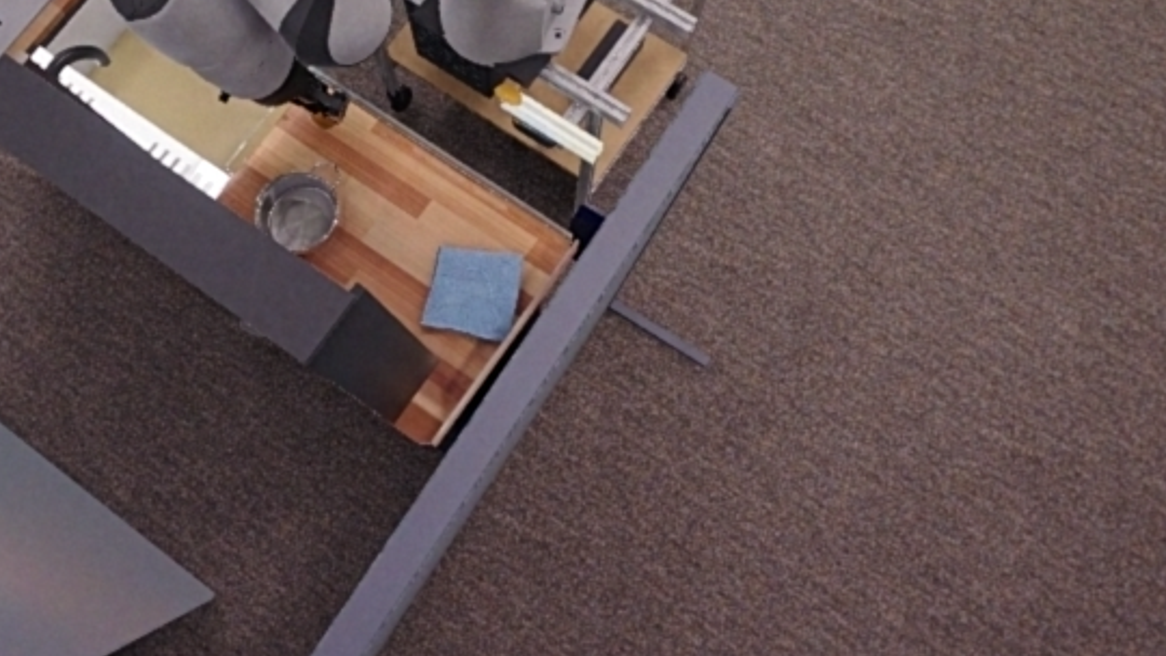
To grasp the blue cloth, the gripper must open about 100 millimetres.
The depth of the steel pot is 971 millimetres.
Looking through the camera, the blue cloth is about 930 millimetres away.
